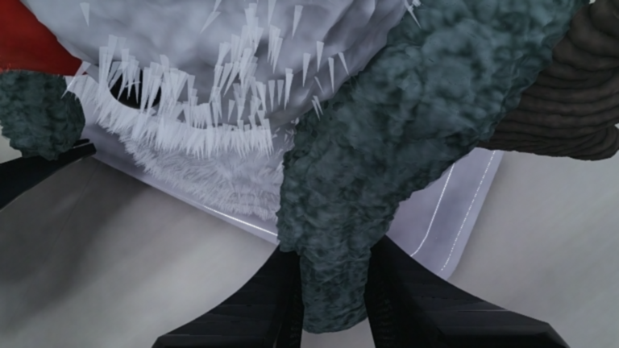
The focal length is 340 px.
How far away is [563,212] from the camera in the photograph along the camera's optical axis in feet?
0.617

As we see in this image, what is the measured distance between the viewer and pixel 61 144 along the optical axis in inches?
5.11

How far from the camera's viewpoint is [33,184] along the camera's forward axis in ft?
0.427

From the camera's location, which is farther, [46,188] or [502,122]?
[46,188]

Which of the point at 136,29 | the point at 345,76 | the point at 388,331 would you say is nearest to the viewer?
the point at 136,29

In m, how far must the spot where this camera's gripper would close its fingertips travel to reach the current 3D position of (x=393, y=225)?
0.073

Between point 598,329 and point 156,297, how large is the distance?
0.799 ft

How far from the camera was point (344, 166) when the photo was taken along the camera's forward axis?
7.7 centimetres

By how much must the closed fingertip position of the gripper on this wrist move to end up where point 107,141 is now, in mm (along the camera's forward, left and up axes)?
(73, 126, 48)

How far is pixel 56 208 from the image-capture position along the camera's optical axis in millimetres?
205

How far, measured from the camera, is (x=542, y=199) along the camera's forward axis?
0.622 feet

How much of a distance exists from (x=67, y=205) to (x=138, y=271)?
61 mm

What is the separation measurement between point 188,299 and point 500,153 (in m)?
0.191

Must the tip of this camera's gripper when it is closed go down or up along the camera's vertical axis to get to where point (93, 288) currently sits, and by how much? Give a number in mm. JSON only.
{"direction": "down", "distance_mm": 39}

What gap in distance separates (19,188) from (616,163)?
0.287 m

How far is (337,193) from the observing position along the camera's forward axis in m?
0.084

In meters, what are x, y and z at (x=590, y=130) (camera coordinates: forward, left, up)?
(0.070, -0.058, 0.009)

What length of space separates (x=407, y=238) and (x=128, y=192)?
0.543 ft

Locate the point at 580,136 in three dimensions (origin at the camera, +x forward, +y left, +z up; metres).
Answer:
(0.072, -0.058, 0.008)

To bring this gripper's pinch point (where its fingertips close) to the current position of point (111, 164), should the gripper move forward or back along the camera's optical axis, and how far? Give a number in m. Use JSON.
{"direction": "forward", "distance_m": 0.066}

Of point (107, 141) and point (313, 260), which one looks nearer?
point (313, 260)

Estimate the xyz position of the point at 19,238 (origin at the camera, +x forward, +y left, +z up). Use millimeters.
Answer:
(205, 175, -39)

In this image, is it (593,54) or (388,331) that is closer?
(593,54)

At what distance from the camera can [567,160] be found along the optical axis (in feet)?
0.627

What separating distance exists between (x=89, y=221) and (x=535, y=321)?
22.4 centimetres

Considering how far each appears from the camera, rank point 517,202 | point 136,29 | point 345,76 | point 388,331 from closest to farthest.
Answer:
point 136,29 → point 345,76 → point 388,331 → point 517,202

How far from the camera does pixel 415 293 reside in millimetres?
72
